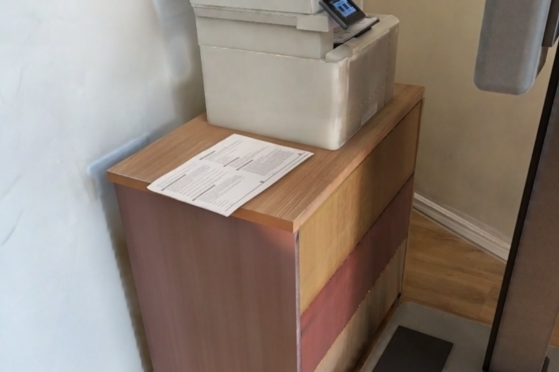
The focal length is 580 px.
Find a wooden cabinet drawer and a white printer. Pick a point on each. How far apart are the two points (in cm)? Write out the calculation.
Wooden cabinet drawer: pixel (382, 173), depth: about 140.6 cm
White printer: pixel (258, 22), depth: about 119.5 cm
Difference across the image: about 42.1 cm
Depth difference = 140.6 - 119.5 = 21.1 cm
Straight-line distance = sqrt(difference across the image^2 + depth difference^2) = sqrt(42.1^2 + 21.1^2) = 47.1 cm
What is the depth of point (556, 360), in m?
1.432
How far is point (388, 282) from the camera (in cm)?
173.5
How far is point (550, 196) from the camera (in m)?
1.021
